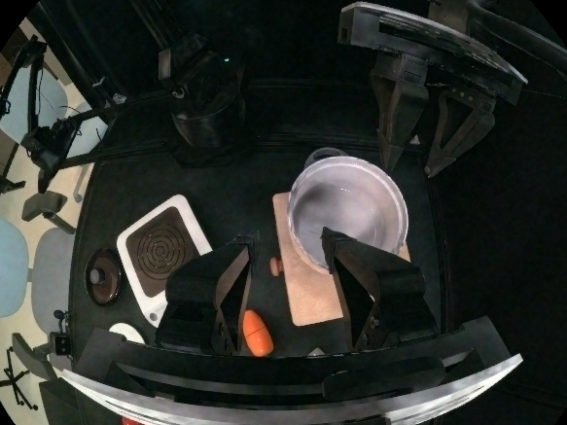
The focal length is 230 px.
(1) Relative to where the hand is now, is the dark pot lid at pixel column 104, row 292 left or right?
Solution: left
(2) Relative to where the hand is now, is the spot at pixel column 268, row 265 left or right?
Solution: left
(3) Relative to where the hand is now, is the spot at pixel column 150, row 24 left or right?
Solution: left
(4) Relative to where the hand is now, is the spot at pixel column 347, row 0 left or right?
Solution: right
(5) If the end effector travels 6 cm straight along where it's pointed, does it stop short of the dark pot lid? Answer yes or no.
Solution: yes
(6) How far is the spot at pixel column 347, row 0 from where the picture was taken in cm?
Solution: 24.6 cm
